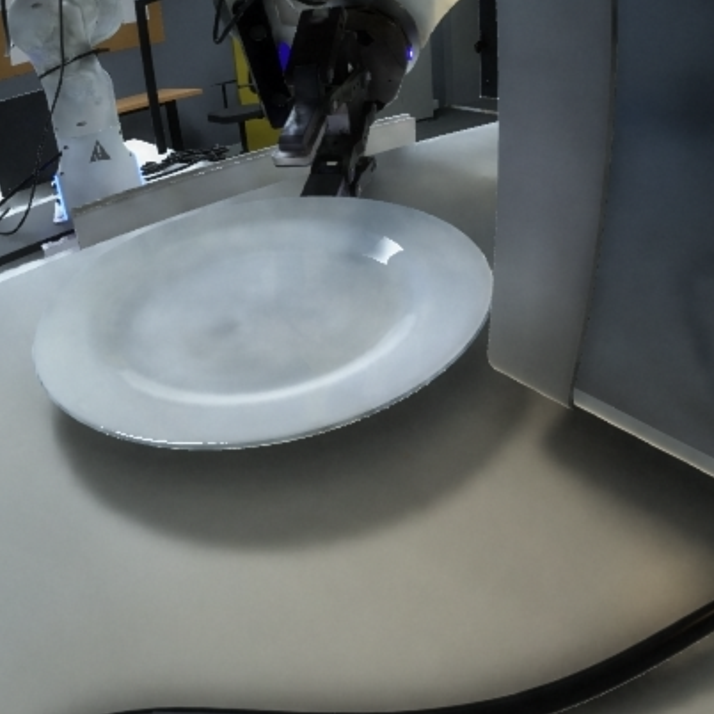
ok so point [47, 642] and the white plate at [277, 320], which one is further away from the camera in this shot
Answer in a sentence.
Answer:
That would be the white plate at [277, 320].
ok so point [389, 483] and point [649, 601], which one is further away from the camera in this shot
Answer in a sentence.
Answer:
That would be point [389, 483].
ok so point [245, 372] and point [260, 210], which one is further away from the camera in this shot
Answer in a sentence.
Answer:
That would be point [260, 210].
